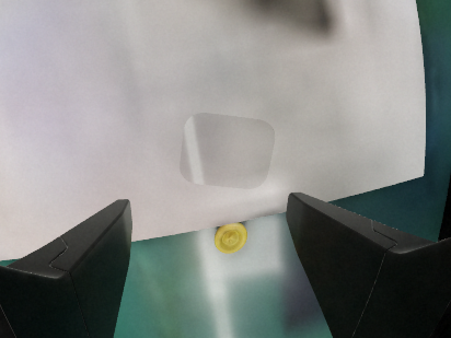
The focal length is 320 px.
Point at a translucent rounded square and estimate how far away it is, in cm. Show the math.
Position in the image: (219, 139)
Endpoints: (181, 145), (271, 157)
Size in the image = √((271 − 181)² + (157 − 145)²) = 91 px
True size ≈ 4.4 cm
Distance = focal length × true size ÷ size in the image = 320 × 4.4 ÷ 91 = 15.5 cm
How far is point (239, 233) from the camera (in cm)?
17.1
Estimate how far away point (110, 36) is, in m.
0.13
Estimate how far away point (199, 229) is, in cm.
17.0
